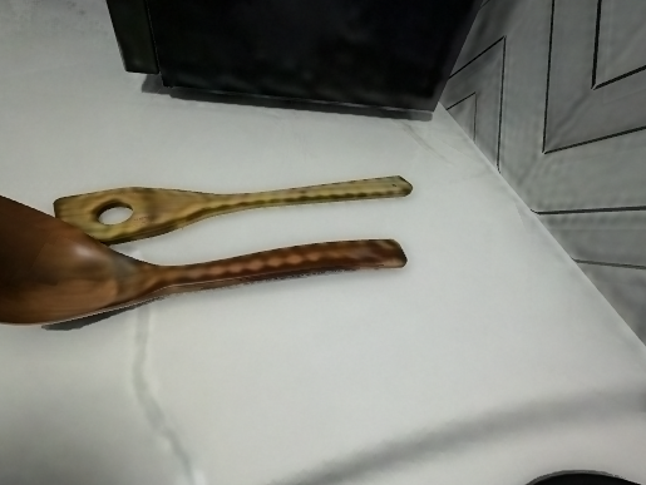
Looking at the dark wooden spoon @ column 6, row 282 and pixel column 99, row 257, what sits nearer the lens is the dark wooden spoon @ column 6, row 282.
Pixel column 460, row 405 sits 18.4 cm from the camera.
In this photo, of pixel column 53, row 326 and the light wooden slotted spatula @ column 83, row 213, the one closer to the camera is pixel column 53, row 326.
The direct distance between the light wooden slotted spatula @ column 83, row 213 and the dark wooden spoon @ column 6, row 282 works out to 7.7 cm.
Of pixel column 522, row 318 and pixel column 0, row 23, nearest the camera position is pixel column 522, row 318.
